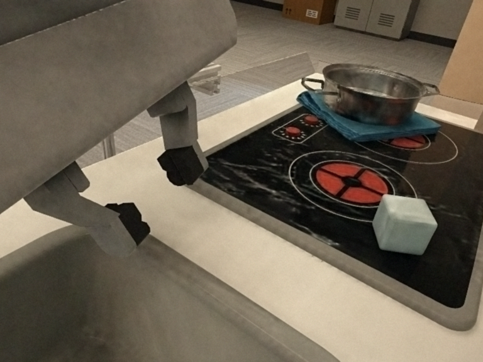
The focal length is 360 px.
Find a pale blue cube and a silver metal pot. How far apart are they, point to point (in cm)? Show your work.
Pale blue cube: at (417, 221), depth ≈ 18.9 cm
Silver metal pot: at (382, 91), depth ≈ 39.3 cm
Gap across the image ≈ 13.3 cm
Depth gap = 39.3 − 18.9 = 20.4 cm
Distance = √(gap across the image² + depth gap²) = √(13.3² + 20.4²) = 24.4 cm
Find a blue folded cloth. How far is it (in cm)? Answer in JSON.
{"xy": [351, 127], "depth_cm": 32.2}
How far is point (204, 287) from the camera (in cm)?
16.6
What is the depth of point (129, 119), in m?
0.140
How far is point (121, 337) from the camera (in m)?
0.209
